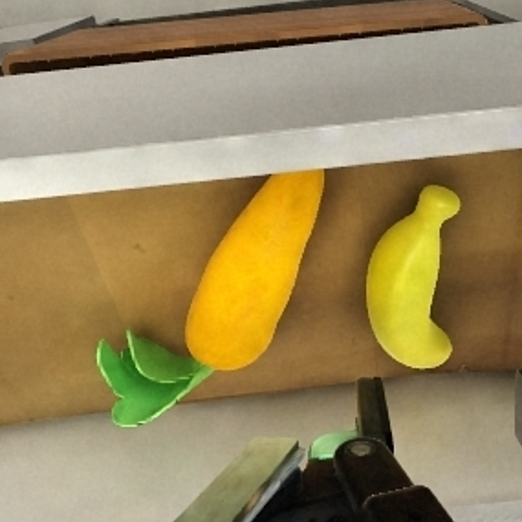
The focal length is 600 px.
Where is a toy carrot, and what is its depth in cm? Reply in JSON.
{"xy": [229, 292], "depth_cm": 23.5}
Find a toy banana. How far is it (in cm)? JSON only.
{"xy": [396, 251], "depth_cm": 24.3}
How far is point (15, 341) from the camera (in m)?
0.29
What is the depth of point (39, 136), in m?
0.18
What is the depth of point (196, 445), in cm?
29.9
